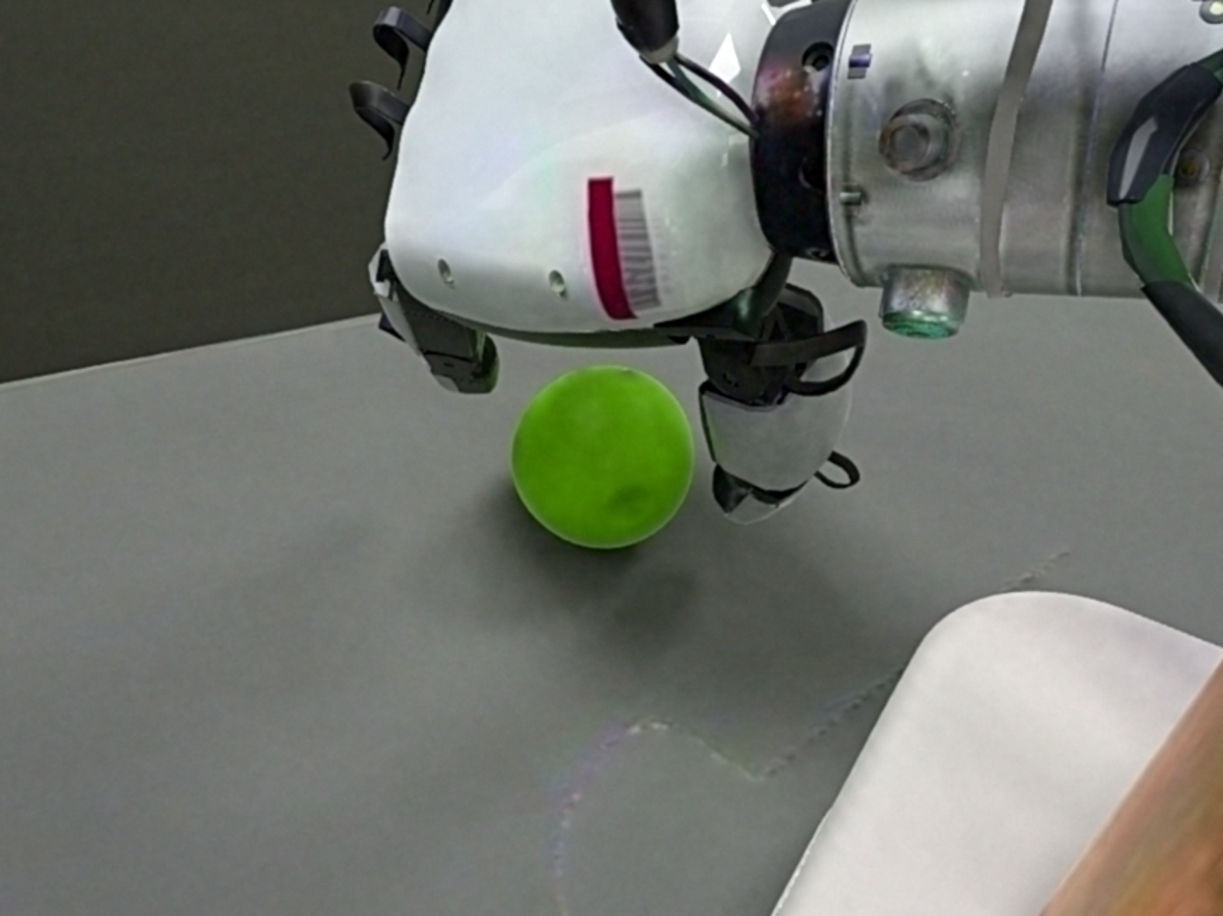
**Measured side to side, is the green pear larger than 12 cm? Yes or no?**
no

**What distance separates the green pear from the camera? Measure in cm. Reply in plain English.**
From the viewpoint of this photo, the green pear is 30.1 cm away.

